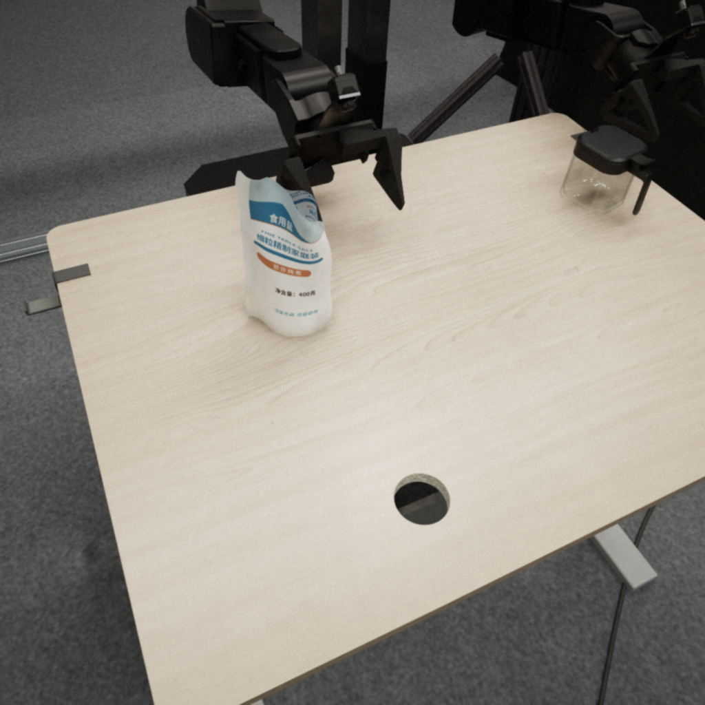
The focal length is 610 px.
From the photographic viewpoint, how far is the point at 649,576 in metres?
1.117

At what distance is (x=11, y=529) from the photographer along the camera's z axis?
115.9cm

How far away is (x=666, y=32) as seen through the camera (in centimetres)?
181.8

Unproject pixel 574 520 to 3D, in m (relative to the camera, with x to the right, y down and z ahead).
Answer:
(0.194, 0.147, 0.536)

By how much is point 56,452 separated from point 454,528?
3.347 ft

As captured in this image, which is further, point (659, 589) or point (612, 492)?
point (659, 589)

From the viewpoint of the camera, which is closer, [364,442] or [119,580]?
[364,442]

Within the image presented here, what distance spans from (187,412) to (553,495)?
1.151 feet

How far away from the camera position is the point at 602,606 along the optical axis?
1.104 meters

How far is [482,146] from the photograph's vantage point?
92.4 centimetres

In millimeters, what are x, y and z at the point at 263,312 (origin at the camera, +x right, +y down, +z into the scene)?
(-97, -44, 664)

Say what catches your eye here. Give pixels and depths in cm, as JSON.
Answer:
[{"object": "jar", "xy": [613, 162], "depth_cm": 75.5}]

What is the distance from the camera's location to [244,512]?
53.0cm

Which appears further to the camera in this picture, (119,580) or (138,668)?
(119,580)

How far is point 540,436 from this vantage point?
0.592m

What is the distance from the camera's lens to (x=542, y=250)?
772mm

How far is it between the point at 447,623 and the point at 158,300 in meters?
0.763

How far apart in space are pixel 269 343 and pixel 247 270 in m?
0.080
